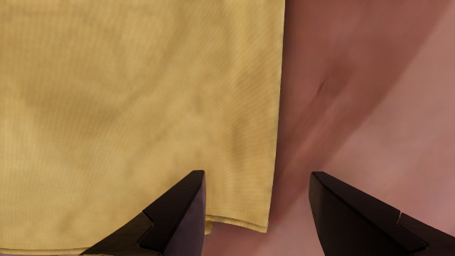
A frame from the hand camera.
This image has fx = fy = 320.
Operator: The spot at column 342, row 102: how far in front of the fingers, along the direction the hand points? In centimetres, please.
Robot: approx. 2.0 cm
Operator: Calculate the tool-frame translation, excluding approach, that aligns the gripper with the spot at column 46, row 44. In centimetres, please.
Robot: left 7.0 cm, then up 4.5 cm
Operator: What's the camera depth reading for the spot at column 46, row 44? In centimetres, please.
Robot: approx. 10.6 cm
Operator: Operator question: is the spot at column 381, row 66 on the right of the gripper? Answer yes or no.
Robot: yes
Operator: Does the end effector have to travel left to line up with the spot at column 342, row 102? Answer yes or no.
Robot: no
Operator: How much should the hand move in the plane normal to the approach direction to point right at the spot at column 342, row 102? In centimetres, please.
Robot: right 3.2 cm, then up 2.3 cm
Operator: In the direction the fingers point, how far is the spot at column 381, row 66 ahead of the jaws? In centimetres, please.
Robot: approx. 1.9 cm
